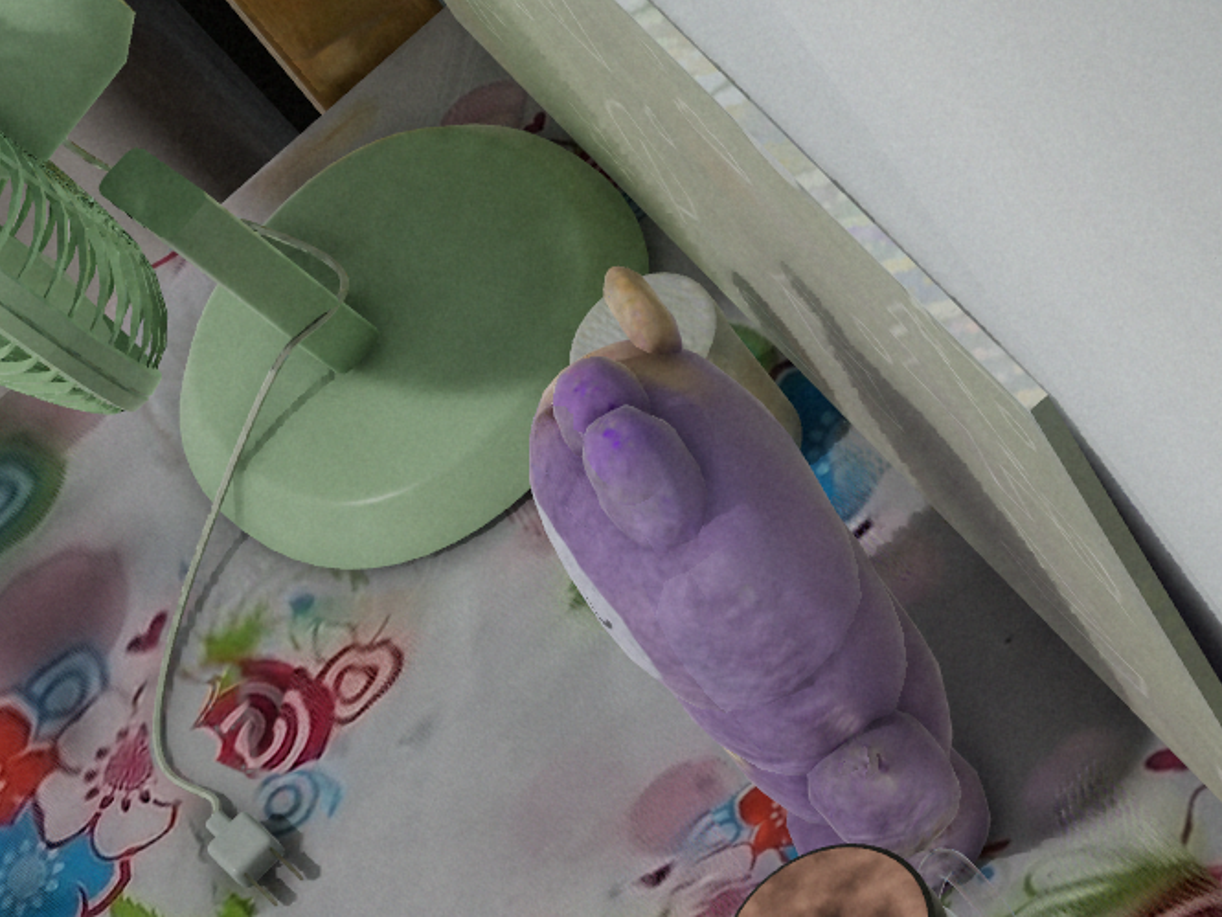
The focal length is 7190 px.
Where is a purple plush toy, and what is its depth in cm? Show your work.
Position in the image: (833, 647)
Edge pixels: (639, 666), (848, 529)
Apparent size = √((848 − 639)² + (666 − 529)²) = 250 px
True size ≈ 8.1 cm
Depth = focal length × true size ÷ apparent size = 7190 × 8.1 ÷ 250 = 233.0 cm
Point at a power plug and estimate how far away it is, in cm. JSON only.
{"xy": [237, 844], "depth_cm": 251.0}
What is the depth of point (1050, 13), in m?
1.258
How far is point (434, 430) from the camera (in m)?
2.559
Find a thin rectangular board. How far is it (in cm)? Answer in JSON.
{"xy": [912, 350], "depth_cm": 222.8}
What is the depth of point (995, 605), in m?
2.440
